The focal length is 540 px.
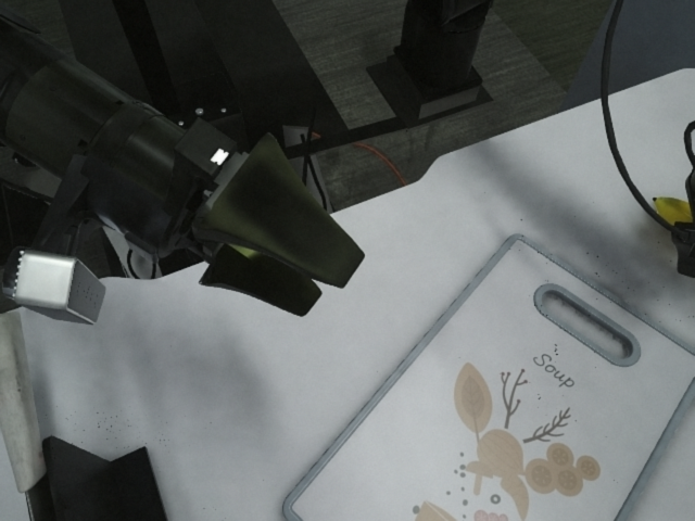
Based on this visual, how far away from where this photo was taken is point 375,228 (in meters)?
0.591

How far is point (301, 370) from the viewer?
511 millimetres

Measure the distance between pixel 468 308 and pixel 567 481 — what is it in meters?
0.173

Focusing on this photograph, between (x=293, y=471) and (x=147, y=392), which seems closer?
(x=293, y=471)

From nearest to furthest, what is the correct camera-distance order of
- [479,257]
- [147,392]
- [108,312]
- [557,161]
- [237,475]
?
[237,475]
[147,392]
[108,312]
[479,257]
[557,161]

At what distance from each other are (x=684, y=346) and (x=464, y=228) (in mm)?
241

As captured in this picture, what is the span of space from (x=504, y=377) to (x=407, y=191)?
0.233m

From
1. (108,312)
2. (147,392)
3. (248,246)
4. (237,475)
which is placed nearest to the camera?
(248,246)

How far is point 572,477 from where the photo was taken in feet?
1.509

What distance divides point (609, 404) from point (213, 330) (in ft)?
1.240

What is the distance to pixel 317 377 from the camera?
20.02 inches

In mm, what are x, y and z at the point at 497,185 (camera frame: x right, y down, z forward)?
(174, -87, 624)

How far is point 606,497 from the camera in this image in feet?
1.484

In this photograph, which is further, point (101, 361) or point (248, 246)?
point (101, 361)

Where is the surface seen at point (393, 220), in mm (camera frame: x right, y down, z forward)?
(51, -44, 597)

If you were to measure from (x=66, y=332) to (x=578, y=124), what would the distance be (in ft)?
2.064

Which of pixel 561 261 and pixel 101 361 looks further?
pixel 561 261

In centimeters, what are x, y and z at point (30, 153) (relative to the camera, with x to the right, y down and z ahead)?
(-15.5, -5.2, 26.4)

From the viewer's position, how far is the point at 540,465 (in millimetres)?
464

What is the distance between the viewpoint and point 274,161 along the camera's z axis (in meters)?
0.236

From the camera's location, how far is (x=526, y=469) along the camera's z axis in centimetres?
46.2

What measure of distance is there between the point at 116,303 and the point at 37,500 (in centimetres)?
23.6

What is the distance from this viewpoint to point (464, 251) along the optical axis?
580 millimetres
